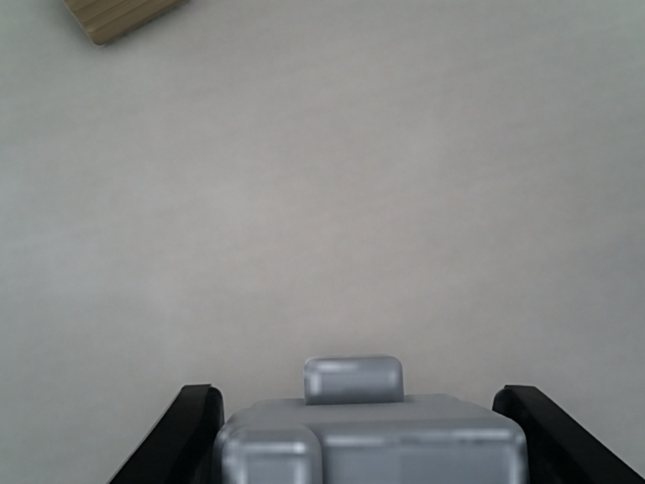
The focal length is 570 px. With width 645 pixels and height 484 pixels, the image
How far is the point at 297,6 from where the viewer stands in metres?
0.168

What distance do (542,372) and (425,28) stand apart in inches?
4.02

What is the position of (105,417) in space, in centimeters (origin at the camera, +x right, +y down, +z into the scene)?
(-5.7, 4.6, 14.9)

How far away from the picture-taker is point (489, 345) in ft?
0.511

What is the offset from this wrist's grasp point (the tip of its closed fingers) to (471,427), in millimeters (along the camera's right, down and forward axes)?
(13, -7, -16)

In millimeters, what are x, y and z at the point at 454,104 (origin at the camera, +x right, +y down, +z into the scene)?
(38, -39, 165)

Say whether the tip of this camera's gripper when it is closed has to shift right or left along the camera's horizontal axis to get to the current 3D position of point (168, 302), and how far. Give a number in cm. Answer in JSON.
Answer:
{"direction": "left", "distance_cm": 4.7}

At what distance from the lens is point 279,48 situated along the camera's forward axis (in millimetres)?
166

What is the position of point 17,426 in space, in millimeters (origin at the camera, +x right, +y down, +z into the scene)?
(-80, 48, 148)

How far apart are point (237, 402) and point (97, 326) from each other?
0.043 metres

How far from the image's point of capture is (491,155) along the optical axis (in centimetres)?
16.4

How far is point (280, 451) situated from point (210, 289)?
0.093 meters

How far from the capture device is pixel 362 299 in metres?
0.156

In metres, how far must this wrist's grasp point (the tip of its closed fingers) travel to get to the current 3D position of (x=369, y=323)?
0.069

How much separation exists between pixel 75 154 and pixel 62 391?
65mm

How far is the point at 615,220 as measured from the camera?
16.2 cm

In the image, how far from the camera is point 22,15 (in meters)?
0.165

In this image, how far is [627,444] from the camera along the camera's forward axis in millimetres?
153

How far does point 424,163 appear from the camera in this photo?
163 millimetres

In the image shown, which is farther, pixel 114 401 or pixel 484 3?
pixel 484 3

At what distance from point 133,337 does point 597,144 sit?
0.459 ft

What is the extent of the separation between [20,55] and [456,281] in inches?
5.49
